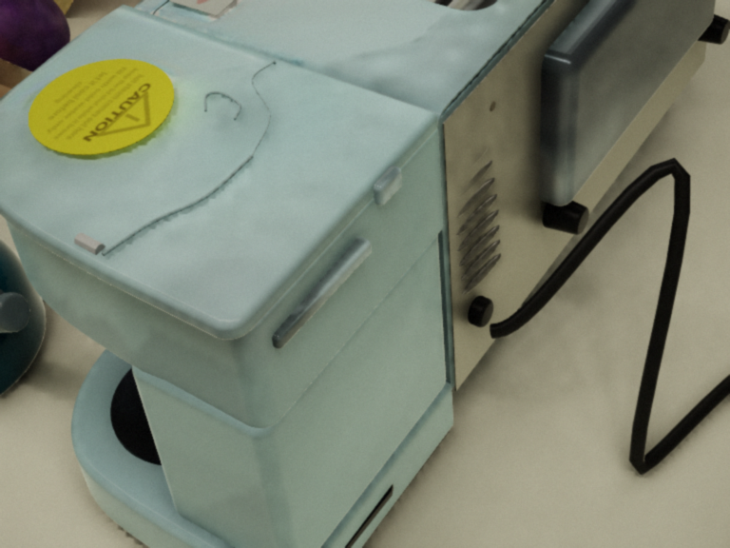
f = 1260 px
Operator: Between the black power cord at pixel column 678, row 223 and the surface at column 617, row 523, how far is it (inches)? Use a full sentence.
Robot: The Euclidean distance from the surface at column 617, row 523 to the black power cord at pixel column 678, row 223 measures 5.8 in.
Operator: Between the surface at column 546, row 476 and the surface at column 43, row 334, how far is it (inches)? Use a full sentence.
Robot: The Euclidean distance from the surface at column 43, row 334 to the surface at column 546, row 476 measures 11.6 in.
Operator: Between the surface at column 432, row 37 and the surface at column 683, row 134, how far is it (inches)? Use a full sentence.
Robot: The Euclidean distance from the surface at column 683, row 134 to the surface at column 432, row 37 measures 12.3 in.
Operator: Between the surface at column 357, row 324 and the surface at column 480, row 319, how far is it (inches)? Use a full sentence.
Robot: The Euclidean distance from the surface at column 480, row 319 to the surface at column 357, row 324 measures 4.3 in.
Operator: Which is closer to where the photo was taken from, the surface at column 683, row 134 or the black power cord at pixel column 678, row 223? Use a full sentence.
Robot: Comparing the surface at column 683, row 134 with the black power cord at pixel column 678, row 223, the nearer to the camera is the black power cord at pixel column 678, row 223.
